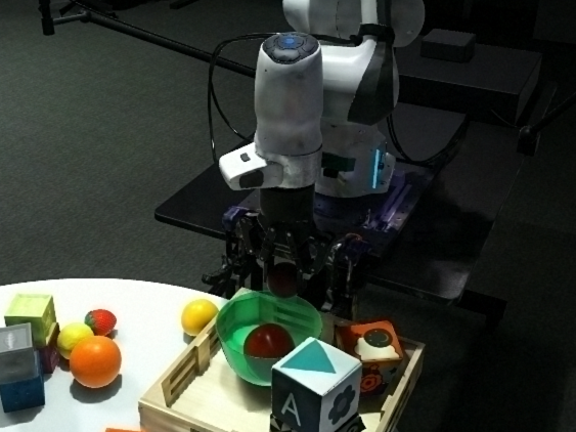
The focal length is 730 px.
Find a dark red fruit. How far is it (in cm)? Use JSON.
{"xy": [277, 287], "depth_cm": 102.6}
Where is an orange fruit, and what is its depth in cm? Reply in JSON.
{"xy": [105, 358], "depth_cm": 100.9}
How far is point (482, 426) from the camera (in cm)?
194.7
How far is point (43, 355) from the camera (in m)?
1.053
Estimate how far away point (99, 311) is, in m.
1.126
